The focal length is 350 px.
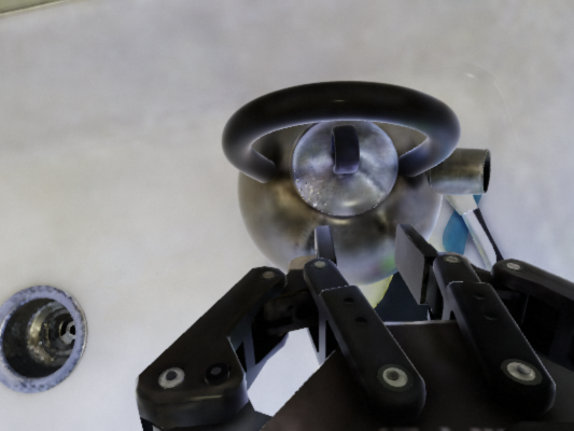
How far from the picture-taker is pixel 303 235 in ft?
0.83

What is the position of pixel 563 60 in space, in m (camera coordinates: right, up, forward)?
(0.243, 0.135, 0.293)

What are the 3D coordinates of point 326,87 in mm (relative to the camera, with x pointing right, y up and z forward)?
(18, 56, 150)

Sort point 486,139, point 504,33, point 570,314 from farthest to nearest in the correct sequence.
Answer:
point 486,139 > point 504,33 > point 570,314

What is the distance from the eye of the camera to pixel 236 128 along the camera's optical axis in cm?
17.7

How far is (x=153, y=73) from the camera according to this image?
0.34 metres

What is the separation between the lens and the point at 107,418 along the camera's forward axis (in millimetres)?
365

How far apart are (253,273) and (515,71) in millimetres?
376

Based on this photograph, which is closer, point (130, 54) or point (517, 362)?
point (517, 362)

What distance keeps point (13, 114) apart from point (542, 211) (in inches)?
21.31

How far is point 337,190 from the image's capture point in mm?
234

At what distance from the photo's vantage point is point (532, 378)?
0.214 feet

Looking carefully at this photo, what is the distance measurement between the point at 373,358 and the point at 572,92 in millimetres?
345

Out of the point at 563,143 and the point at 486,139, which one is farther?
the point at 486,139

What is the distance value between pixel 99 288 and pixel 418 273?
36.9 centimetres

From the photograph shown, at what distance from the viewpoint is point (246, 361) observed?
3.99 inches

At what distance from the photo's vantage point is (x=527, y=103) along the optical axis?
13.48 inches
